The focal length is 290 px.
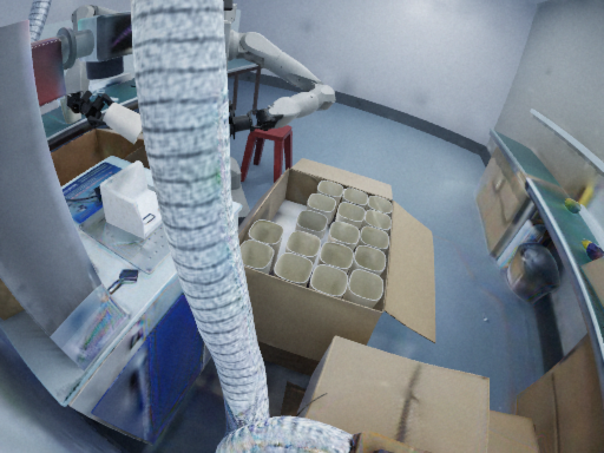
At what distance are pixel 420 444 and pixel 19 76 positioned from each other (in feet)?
3.20

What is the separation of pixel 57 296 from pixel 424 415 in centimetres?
82.2

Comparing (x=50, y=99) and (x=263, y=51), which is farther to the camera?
(x=263, y=51)

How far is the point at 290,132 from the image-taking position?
2.24 meters

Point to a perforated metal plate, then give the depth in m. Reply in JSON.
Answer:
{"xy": [146, 249], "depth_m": 0.655}

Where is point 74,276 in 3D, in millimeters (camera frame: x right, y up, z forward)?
(-398, -88, 392)

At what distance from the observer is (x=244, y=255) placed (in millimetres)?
911

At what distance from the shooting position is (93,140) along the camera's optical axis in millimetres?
1348

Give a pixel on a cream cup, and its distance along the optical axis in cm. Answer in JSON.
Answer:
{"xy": [130, 127], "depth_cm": 90.3}

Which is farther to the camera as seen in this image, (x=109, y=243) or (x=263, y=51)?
(x=263, y=51)

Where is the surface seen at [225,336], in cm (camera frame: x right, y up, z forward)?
(-14.8, -21.4, 51.9)

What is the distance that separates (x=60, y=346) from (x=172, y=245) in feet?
1.04

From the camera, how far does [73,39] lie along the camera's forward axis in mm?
314

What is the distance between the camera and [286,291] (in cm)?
79.5

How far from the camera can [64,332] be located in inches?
14.91

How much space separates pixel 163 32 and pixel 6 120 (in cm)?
22.4

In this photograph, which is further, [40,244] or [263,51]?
[263,51]

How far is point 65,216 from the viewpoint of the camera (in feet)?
1.13

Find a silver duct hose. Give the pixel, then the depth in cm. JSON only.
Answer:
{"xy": [178, 37], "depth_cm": 25.2}

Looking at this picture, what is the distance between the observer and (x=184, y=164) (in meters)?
0.34

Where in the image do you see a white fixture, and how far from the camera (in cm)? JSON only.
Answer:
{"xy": [140, 202], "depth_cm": 75.8}
